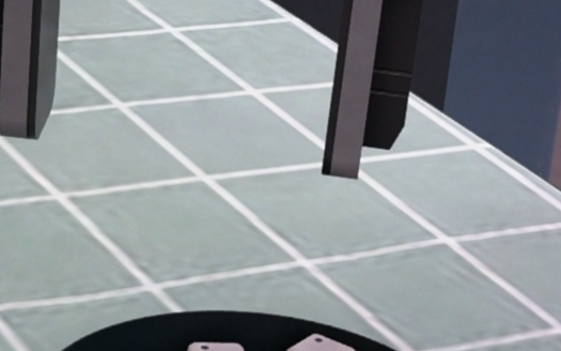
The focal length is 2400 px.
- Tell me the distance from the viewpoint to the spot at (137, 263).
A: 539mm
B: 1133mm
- A
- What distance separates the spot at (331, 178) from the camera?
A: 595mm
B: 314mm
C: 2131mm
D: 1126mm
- A
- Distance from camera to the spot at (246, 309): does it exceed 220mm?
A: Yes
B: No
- A
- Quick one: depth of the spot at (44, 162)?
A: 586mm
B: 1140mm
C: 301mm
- A
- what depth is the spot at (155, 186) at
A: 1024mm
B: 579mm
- B
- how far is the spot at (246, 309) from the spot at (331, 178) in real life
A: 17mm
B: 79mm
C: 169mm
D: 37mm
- B
